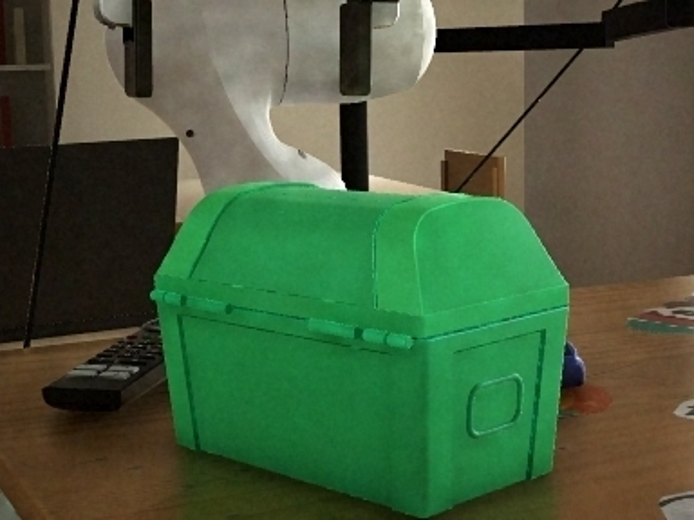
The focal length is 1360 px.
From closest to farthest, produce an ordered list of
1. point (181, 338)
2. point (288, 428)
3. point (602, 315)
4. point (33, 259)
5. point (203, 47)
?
point (288, 428) < point (181, 338) < point (602, 315) < point (203, 47) < point (33, 259)

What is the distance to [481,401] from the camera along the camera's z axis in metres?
0.45

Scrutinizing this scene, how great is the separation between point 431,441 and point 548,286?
0.239 ft

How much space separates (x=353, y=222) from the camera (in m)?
0.46

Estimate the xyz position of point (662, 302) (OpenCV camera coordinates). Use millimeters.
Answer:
(185, 25, 806)

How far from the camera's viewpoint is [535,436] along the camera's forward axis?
0.47m

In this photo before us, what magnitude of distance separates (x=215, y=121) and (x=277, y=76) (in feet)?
0.19

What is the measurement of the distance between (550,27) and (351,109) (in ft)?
0.87

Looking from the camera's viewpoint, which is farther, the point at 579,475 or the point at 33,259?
the point at 33,259

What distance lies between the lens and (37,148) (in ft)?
5.61

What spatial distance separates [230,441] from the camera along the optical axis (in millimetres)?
504

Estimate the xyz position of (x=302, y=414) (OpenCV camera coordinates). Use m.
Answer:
(-0.015, 0.053, 0.471)

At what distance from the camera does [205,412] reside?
511 mm

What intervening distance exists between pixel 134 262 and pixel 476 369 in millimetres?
1425

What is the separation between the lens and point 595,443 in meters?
0.52

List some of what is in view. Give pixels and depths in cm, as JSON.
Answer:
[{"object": "black remote control", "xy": [121, 383], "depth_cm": 57.5}]

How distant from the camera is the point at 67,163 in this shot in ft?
5.69

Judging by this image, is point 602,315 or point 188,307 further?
point 602,315
